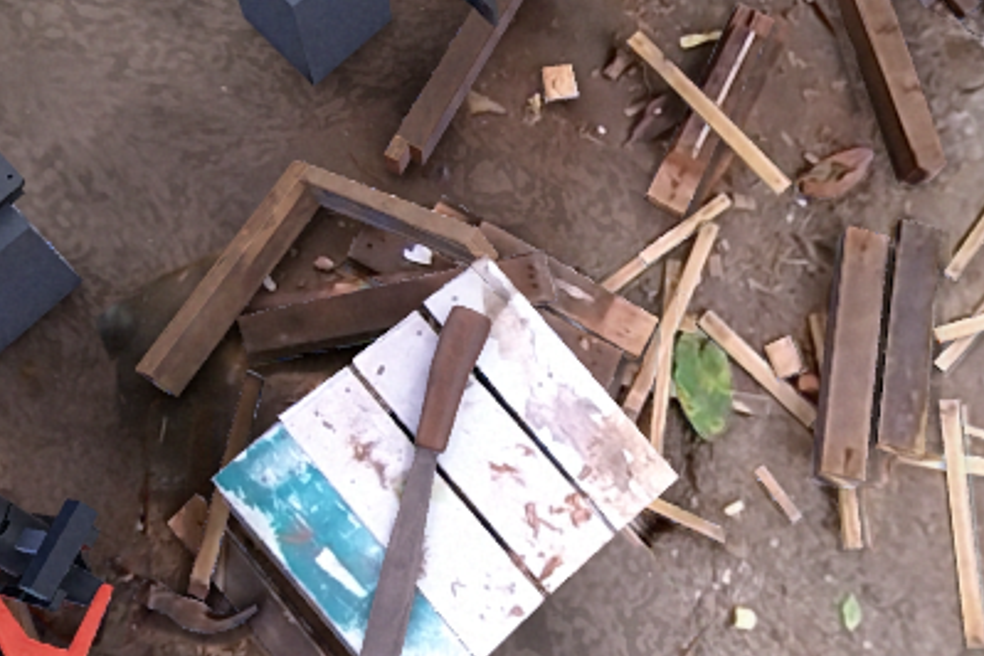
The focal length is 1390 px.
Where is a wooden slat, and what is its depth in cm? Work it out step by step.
Position in the image: (950, 435)
Edge pixels: (948, 399), (976, 648)
Size in pixels = sqrt((976 - 948)**2 + (648 - 399)**2) = 251 px
Actual size ~ 27.9 cm
Distance from the camera = focal length * actual size / size in pixels = 1390 * 27.9 / 251 = 154.5 cm
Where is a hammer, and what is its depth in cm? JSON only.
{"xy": [178, 612], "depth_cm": 154.3}
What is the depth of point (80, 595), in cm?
145.6
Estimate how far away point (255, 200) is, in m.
1.76
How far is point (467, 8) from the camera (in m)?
1.87
